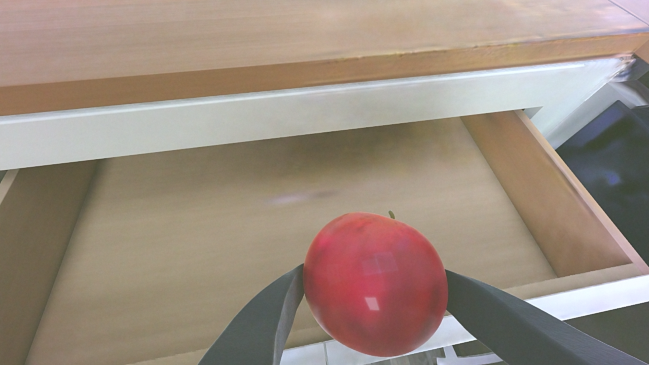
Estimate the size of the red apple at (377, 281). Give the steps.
Physical size ≈ 6.6 cm
Endpoints: (334, 339), (416, 229)
Apparent size = √((416 - 334)² + (339 - 229)²) = 137 px
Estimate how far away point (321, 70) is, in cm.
23.5
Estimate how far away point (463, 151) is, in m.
0.432
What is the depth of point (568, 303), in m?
0.214
